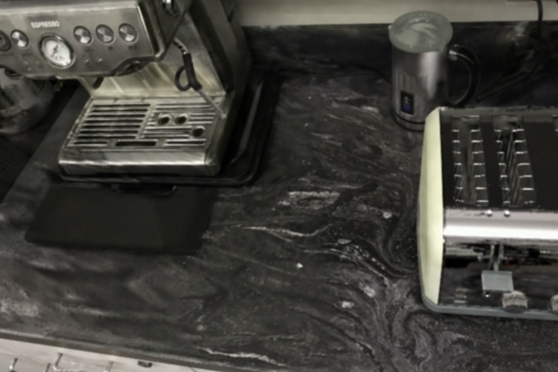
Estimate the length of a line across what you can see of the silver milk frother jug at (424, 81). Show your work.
Real size ~ 13.9 cm
Edges: (392, 82), (479, 81)
Size in the image = sqrt((479 - 392)**2 + (82 - 81)**2) = 87 px
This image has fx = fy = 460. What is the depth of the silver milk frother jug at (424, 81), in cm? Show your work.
Depth = focal length * real size / size in the image = 460 * 13.9 / 87 = 73.5 cm
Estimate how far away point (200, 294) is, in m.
0.700
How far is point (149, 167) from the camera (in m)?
0.789
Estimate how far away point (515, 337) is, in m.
0.600
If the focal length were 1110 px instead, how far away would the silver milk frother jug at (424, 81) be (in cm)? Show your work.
Depth = focal length * real size / size in the image = 1110 * 13.9 / 87 = 177.3 cm
